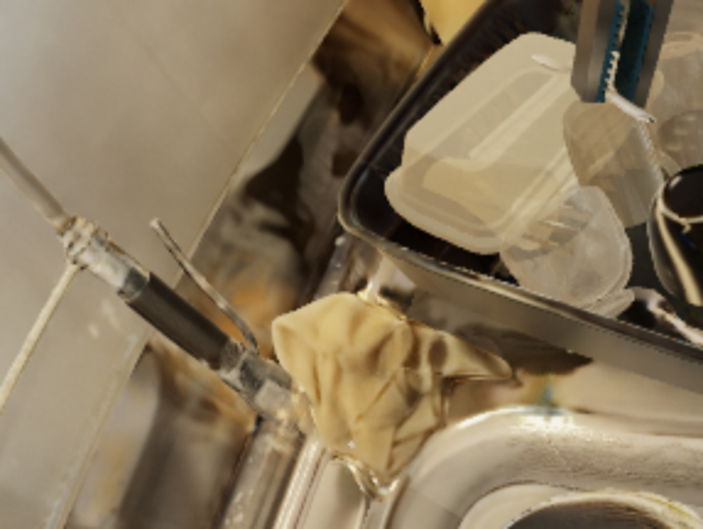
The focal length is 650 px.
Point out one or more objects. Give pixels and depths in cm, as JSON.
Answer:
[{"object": "beige cloth", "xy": [415, 368], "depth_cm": 48.8}]

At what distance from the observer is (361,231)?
46.5cm

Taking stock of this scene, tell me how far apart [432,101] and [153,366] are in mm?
300

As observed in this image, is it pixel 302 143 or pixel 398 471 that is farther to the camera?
pixel 302 143

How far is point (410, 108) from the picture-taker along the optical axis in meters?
0.511

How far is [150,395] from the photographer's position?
0.429 meters

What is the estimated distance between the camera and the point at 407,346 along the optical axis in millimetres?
480

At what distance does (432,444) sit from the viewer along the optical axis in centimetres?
46.8

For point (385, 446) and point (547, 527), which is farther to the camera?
point (385, 446)

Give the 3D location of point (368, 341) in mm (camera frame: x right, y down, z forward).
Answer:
(12, 58, 491)

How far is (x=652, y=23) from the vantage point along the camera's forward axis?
0.213 metres

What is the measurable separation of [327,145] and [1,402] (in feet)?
1.206

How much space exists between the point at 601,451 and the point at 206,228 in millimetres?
329

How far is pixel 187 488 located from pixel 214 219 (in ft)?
0.641

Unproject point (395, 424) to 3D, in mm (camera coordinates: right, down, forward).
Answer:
(30, 121, 481)

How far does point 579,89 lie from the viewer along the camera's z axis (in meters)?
0.240

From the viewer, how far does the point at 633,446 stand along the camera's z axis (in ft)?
1.351
